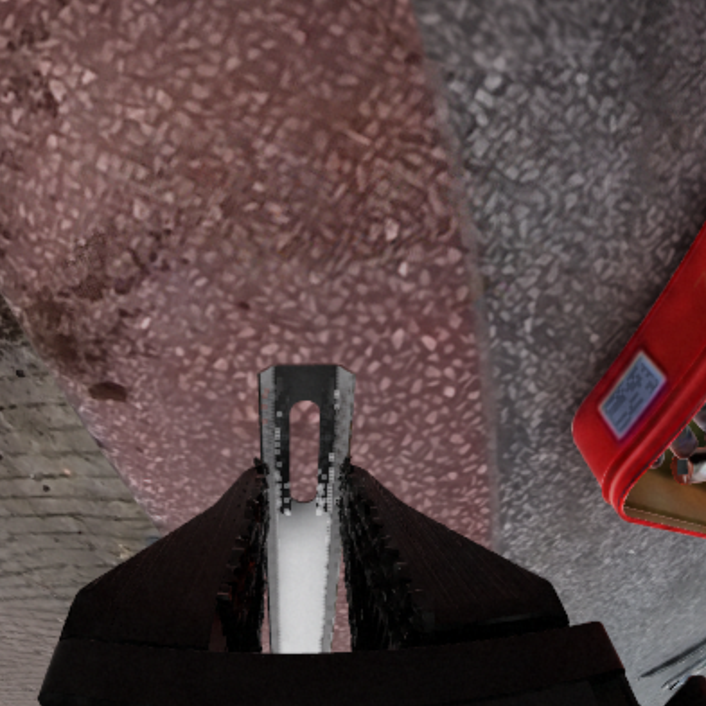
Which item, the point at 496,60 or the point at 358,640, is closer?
the point at 358,640

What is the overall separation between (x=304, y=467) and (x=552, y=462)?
0.140m

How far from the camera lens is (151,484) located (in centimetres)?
25.1

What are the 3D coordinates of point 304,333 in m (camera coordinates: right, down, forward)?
(-0.020, -0.008, 0.216)

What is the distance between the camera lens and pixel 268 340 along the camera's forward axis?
215 millimetres

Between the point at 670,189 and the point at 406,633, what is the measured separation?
0.730 feet

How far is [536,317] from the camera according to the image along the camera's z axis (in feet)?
0.752

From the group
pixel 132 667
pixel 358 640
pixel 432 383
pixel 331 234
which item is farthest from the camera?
pixel 432 383

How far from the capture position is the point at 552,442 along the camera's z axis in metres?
0.275

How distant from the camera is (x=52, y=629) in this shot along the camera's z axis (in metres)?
0.622

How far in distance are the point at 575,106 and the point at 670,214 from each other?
73mm

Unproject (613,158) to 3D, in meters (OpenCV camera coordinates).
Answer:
(0.109, -0.078, 0.193)

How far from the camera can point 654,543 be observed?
360 mm

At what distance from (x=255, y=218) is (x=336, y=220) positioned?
3.0 cm

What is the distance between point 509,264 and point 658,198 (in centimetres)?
7.9

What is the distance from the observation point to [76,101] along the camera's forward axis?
0.498 ft

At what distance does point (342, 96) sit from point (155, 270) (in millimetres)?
95

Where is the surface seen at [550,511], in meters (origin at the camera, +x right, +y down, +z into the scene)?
(0.126, 0.098, 0.310)

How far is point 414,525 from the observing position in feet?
0.294

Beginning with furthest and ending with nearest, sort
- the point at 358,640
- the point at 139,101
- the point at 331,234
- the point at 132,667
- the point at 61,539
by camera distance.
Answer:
the point at 61,539, the point at 331,234, the point at 139,101, the point at 358,640, the point at 132,667

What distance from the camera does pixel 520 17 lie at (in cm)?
15.8

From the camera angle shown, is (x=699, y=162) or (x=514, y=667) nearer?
(x=514, y=667)
